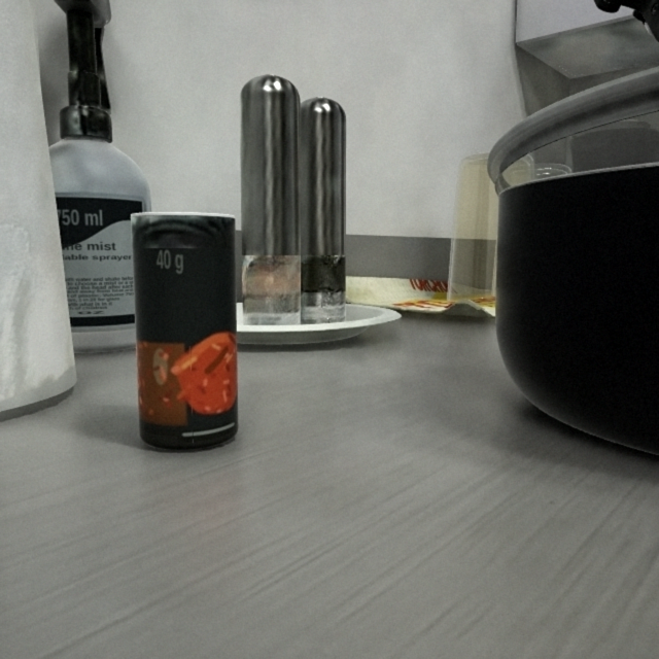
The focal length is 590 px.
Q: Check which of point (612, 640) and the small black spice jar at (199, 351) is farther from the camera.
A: The small black spice jar at (199, 351)
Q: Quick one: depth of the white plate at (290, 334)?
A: Roughly 46.7 centimetres
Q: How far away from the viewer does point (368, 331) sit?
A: Roughly 57.7 centimetres
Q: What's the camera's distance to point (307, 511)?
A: Roughly 17.5 centimetres
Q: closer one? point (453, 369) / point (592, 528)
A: Point (592, 528)
